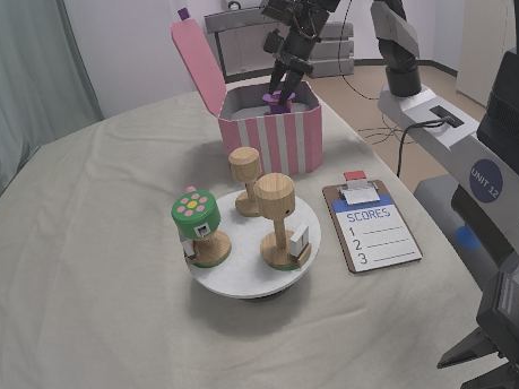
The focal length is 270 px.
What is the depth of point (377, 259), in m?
0.365
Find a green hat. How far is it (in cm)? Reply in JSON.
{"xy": [197, 204], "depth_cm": 27.5}
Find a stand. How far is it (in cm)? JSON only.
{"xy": [278, 249], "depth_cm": 30.6}
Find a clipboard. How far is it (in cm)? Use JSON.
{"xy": [362, 193], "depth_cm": 45.4}
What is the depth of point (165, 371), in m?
0.294
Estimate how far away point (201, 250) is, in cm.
32.0
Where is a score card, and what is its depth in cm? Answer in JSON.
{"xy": [368, 236], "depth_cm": 39.6}
